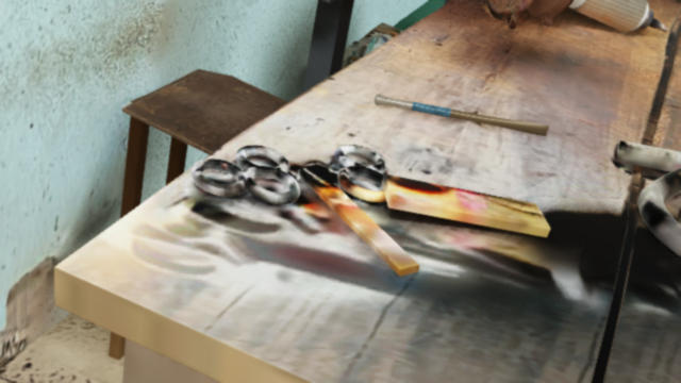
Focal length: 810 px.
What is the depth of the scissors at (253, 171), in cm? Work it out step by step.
Physical span ≈ 8.3 cm
Edge pixels: (194, 163), (294, 178)
Span in pixels = √((294 − 194)² + (178 − 163)²) = 101 px
Distance = focal length × physical span / span in pixels = 810 × 8.3 / 101 = 66.6 cm
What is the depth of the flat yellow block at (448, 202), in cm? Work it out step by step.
Physical span ≈ 14.5 cm
Edge pixels: (383, 190), (547, 222)
Span in pixels = √((547 − 383)² + (222 − 190)²) = 167 px
Distance = focal length × physical span / span in pixels = 810 × 14.5 / 167 = 70.3 cm
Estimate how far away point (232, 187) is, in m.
0.646
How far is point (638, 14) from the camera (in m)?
1.276
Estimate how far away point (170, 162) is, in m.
1.730
